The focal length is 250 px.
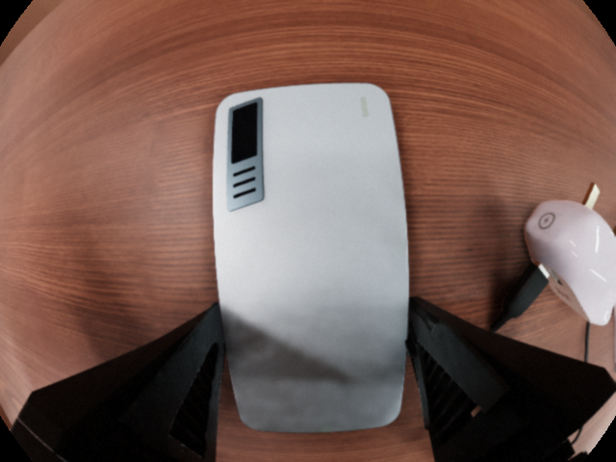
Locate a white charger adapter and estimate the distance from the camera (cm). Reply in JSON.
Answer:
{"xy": [577, 251], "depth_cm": 5.4}

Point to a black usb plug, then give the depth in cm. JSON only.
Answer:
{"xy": [515, 308], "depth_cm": 8.5}

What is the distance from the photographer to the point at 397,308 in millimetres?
83

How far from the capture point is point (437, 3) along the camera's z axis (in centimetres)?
9.5

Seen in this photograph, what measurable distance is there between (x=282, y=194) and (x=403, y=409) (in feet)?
0.395

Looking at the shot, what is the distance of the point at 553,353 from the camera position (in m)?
0.030

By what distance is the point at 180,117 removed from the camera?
0.100m

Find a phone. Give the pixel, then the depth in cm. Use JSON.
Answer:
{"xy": [297, 183], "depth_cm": 8.6}

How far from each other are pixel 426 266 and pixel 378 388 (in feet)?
0.181

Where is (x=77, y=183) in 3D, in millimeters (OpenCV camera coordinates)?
(-140, -29, 102)

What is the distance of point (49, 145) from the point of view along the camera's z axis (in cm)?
10.3

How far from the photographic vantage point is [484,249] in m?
0.096

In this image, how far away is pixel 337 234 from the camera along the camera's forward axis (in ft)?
0.278

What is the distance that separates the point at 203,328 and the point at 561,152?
216mm

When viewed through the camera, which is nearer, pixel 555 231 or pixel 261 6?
pixel 555 231

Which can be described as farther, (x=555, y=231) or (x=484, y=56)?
(x=484, y=56)

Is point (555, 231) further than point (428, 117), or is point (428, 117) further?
point (428, 117)

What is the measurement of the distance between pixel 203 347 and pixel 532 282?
14.0 cm

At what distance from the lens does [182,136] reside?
0.327 ft

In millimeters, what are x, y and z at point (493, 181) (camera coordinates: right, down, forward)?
(91, -24, 96)
